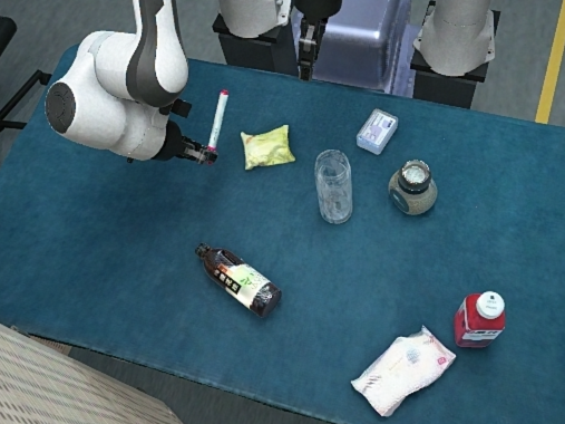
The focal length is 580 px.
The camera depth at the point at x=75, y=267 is one hundred twenty-one centimetres.
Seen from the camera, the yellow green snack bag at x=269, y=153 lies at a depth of one hundred twenty-five centimetres.
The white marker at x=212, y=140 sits one hundred eleven centimetres from the camera.
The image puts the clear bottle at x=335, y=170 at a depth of one hundred ten centimetres.
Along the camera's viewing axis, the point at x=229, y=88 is one hundred thirty-seven centimetres out.
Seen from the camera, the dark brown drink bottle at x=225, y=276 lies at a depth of one hundred nine centimetres.
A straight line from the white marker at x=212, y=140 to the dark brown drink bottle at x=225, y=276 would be twenty-six centimetres long.
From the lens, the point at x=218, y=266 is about one hundred ten centimetres away.
